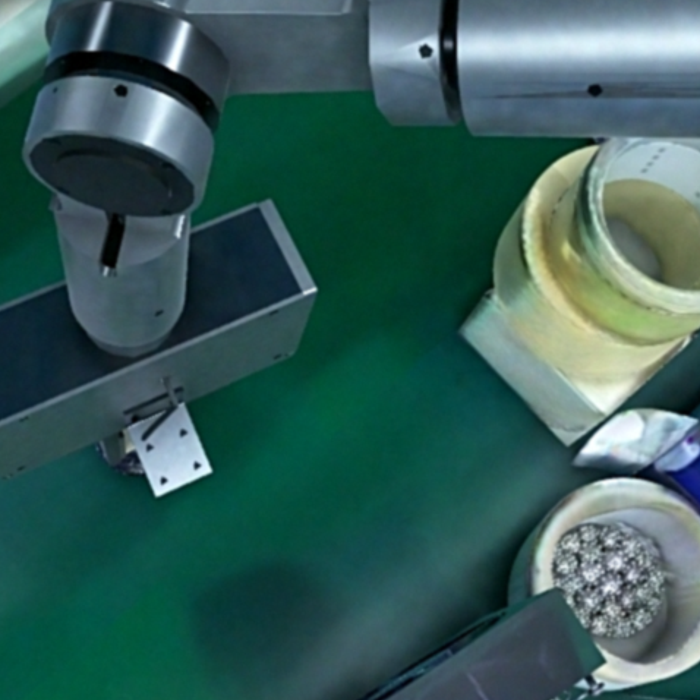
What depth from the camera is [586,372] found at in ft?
2.06

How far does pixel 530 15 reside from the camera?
0.30 meters

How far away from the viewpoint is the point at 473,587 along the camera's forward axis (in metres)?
0.65

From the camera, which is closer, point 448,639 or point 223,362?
point 223,362

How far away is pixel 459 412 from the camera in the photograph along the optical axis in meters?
0.68

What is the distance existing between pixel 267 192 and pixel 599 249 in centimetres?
22.7

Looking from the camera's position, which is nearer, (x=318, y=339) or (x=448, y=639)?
(x=448, y=639)

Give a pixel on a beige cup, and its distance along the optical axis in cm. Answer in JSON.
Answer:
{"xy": [645, 513], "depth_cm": 64.2}

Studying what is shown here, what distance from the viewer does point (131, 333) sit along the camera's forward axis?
43.3cm

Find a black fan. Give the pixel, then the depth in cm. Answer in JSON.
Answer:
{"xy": [492, 671], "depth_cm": 51.5}

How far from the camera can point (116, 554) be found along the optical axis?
2.069ft

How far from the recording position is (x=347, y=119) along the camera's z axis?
730 millimetres

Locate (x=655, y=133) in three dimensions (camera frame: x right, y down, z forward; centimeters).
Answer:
(7.7, -5.4, 31.7)

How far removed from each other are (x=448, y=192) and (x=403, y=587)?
23.1 centimetres

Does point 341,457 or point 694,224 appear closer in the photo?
point 694,224

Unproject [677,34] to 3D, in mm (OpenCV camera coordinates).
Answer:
(76, -73, 294)

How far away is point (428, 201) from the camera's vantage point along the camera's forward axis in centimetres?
72.2

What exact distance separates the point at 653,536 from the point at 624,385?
87mm

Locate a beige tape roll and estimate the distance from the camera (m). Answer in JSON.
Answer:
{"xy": [533, 277], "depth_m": 0.592}
